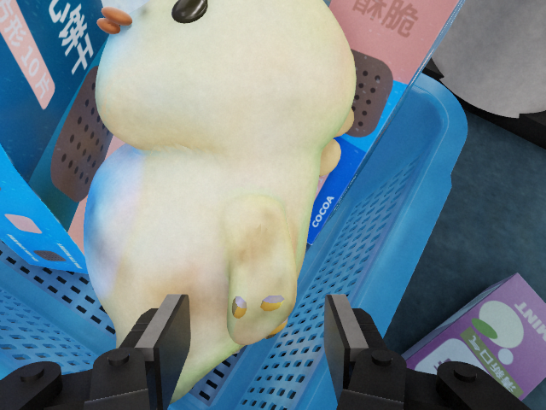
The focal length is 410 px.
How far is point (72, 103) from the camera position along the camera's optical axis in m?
0.192

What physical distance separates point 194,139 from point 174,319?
7.0 centimetres

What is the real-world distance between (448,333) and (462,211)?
124mm

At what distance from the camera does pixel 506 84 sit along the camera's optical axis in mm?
355

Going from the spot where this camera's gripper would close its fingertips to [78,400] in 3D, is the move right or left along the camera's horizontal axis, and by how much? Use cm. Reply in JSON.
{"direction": "left", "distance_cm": 4.0}

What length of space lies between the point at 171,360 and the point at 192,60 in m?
0.100

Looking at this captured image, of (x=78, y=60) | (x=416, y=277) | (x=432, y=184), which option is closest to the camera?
(x=78, y=60)

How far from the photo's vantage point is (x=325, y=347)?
14.6cm

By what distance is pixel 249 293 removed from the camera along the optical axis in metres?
0.146

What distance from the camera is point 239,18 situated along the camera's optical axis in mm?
145

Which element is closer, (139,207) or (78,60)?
(139,207)

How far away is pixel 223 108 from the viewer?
15.0 centimetres

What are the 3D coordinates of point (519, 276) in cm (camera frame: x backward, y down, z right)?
(-27.9, 4.8, 16.7)

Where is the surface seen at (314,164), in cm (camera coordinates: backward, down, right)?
(-18.8, -1.9, 1.9)

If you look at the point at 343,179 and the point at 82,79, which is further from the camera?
the point at 343,179

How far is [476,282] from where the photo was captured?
31.2 cm

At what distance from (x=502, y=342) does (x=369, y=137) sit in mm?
155

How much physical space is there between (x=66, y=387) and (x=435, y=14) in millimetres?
193

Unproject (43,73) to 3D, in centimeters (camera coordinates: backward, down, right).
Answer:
(-16.4, -5.2, -9.1)

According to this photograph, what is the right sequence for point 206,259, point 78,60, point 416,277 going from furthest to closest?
point 416,277 → point 78,60 → point 206,259

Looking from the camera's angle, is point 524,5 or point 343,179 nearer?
point 343,179

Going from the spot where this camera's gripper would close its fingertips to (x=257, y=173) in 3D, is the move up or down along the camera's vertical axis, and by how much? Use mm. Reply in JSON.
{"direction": "up", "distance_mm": 55}

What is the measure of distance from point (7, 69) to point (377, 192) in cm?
21.6

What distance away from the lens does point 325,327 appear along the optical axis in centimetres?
14.6

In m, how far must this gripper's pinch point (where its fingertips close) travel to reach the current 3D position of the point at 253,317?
0.003

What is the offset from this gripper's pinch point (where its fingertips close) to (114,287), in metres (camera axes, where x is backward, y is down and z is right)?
(-0.026, -0.008, -0.060)

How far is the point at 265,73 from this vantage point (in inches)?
5.83
